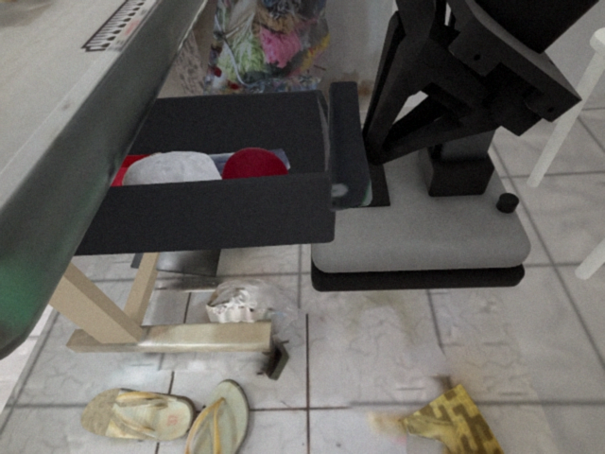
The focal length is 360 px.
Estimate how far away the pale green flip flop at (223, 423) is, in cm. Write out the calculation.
Actual size ≈ 10.2 cm
Edge pixels: (200, 412), (245, 435)
Apparent size = √((245 − 200)² + (435 − 412)²) = 51 px
Distance = focal length × actual size / apparent size = 360 × 10.2 / 51 = 72.0 cm
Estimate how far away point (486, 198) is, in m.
0.833
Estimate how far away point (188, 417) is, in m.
0.755
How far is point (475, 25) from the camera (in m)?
0.131
